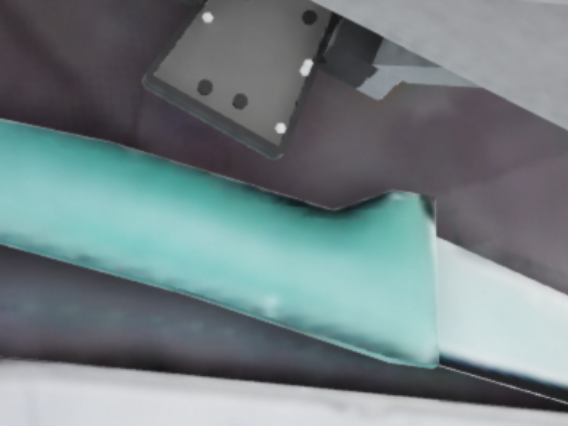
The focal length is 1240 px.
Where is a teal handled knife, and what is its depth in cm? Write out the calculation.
Pixel: (331, 278)
Endpoints: (320, 339), (353, 202)
Size in pixels = √((353 - 320)² + (339 - 202)²) = 141 px
True size ≈ 2.8 cm
Depth = focal length · true size / size in pixels = 1240 · 2.8 / 141 = 24.6 cm
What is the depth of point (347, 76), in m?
0.234
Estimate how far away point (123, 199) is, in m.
0.232
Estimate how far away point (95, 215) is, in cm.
23.0
